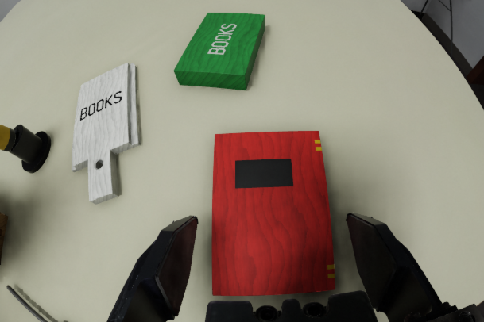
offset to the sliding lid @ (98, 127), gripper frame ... Left: 5.3 inches, up: 1.7 inches, forward: 2.5 inches
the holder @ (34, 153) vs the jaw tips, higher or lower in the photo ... Higher
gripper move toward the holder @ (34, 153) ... Left: 8.4 inches, up: 1.2 inches, forward: 2.0 inches
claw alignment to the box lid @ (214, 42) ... Left: 1.7 inches, up: 4.0 inches
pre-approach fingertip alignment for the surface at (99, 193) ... Left: 4.6 inches, up: 0.2 inches
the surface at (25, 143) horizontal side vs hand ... Left
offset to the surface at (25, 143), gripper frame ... Left: 8.4 inches, up: 1.7 inches, forward: 1.6 inches
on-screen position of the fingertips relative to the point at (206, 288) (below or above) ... Above
